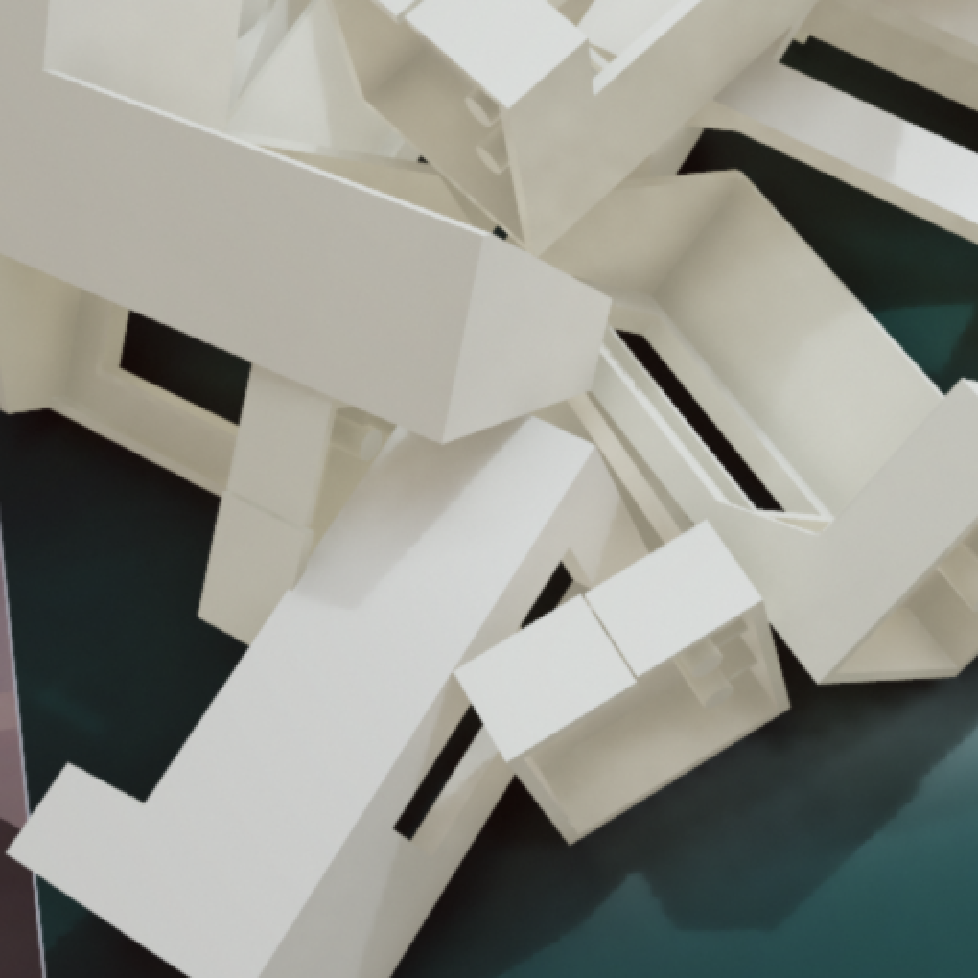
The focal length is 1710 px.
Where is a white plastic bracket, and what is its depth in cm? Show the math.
Location: (309, 948)
Endpoints: (168, 962), (532, 416)
Size in the image = √((532 − 168)² + (962 − 416)²) = 656 px
Real size ≈ 10.4 cm
Distance from the camera = focal length × real size / size in the image = 1710 × 10.4 / 656 = 27.1 cm
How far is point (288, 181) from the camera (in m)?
0.261
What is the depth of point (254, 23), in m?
0.338
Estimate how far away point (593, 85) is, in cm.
27.5
